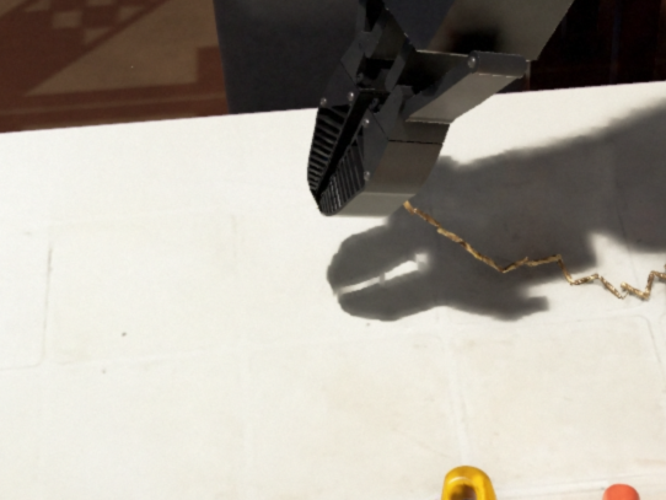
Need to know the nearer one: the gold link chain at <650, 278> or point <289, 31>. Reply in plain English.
The gold link chain at <650, 278> is closest.
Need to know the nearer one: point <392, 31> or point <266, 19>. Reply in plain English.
Point <392, 31> is closest.
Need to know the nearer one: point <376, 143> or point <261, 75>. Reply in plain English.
Point <376, 143> is closest.
